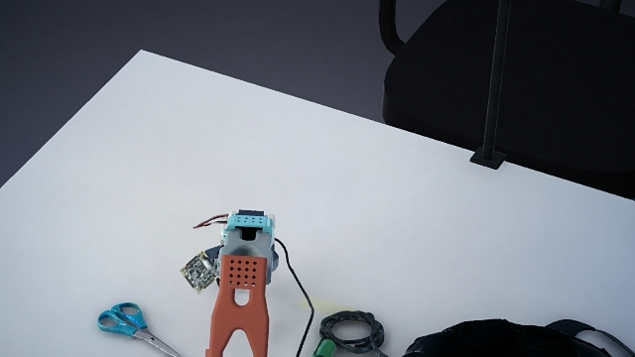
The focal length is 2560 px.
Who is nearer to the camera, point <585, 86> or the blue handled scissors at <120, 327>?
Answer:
the blue handled scissors at <120, 327>
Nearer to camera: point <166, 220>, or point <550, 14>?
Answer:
point <166, 220>
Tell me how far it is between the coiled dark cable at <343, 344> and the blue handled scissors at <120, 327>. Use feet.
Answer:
0.9 feet
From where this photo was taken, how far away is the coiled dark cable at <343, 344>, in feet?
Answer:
9.9 feet
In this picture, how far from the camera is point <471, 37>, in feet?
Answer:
13.5 feet
